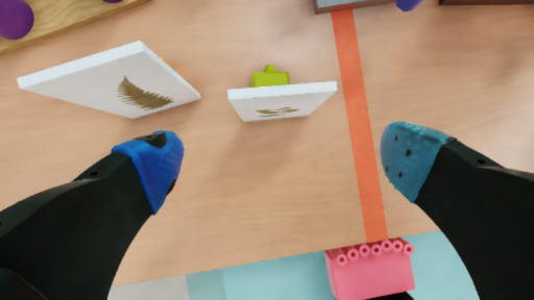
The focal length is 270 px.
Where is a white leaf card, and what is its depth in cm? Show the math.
Position in the image: (270, 88)
Opposite edges: (227, 96), (336, 85)
Size in pixels = √((336 - 227)² + (96 - 85)²) = 110 px
Actual size ≈ 6.0 cm
Depth = focal length × actual size / size in pixels = 270 × 6.0 / 110 = 14.7 cm
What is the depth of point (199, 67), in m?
0.24
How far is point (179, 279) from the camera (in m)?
0.98
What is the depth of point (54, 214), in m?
0.06
